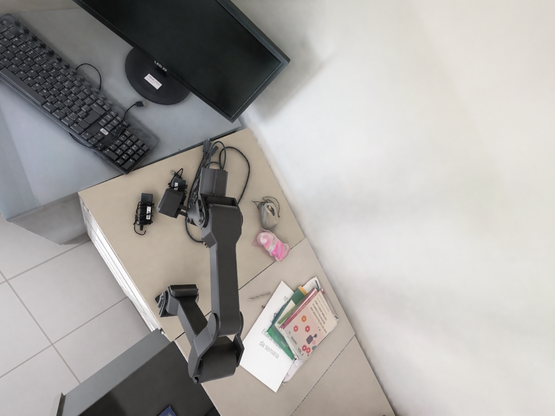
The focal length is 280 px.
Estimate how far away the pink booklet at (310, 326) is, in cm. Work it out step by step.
Actual size ≈ 20.5 cm
Opposite edges: (292, 346), (329, 307)
Size in the image = √((329 − 292)² + (346 − 307)²) = 54 px
Depth = focal length × actual size ÷ size in the image = 280 × 20.5 ÷ 54 = 106.3 cm
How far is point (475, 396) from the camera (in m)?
0.880
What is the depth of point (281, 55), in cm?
67.6
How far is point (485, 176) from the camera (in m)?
0.579
